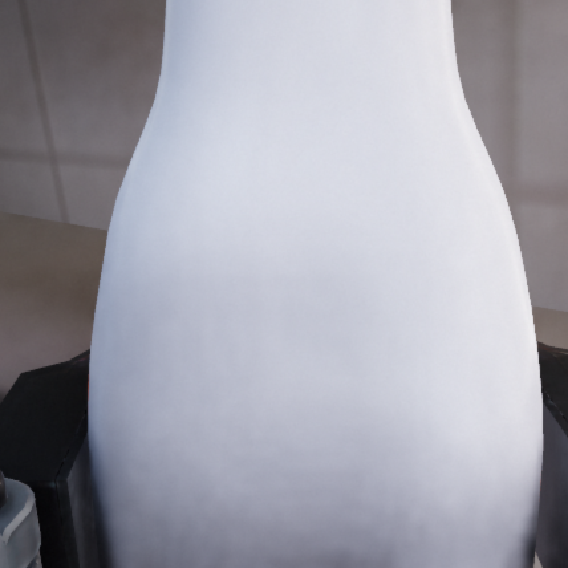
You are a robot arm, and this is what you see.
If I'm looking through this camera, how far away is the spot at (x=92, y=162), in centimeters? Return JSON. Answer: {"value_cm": 88.0}
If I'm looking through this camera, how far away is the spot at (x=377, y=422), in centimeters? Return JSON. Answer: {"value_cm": 7.5}
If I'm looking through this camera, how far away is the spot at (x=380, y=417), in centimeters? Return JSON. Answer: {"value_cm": 7.5}
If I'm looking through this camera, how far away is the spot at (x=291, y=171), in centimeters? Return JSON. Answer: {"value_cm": 8.1}
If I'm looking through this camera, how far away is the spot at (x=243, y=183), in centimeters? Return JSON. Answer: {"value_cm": 8.1}
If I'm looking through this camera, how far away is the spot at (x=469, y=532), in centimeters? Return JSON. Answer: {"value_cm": 7.7}
